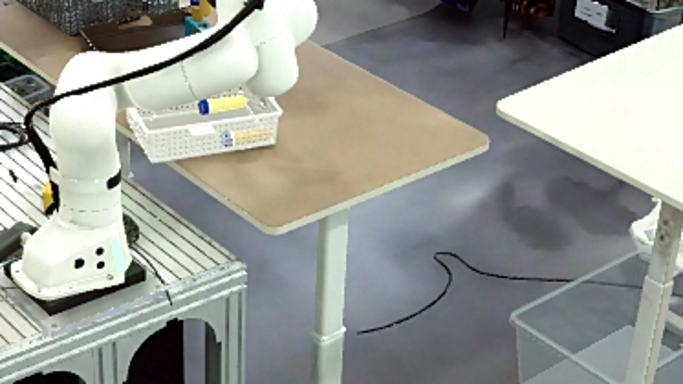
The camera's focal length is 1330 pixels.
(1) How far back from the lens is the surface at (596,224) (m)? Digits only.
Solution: 4.26
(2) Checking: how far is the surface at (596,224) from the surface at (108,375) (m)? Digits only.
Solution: 2.18
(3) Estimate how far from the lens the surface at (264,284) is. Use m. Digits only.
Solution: 3.88
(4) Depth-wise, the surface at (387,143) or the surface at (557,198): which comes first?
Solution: surface at (387,143)
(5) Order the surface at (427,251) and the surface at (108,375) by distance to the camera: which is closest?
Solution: surface at (108,375)
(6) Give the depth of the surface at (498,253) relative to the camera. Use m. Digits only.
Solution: 4.08
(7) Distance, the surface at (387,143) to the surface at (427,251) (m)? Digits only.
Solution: 1.33
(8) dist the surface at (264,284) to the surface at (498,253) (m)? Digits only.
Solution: 0.74
